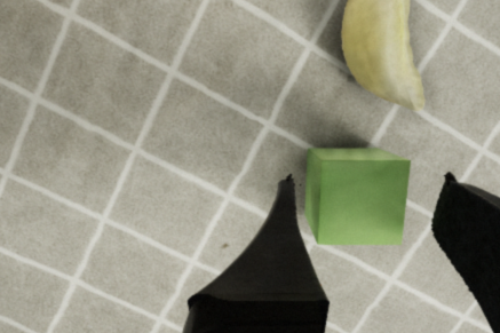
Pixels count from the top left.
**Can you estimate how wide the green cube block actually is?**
4.3 cm

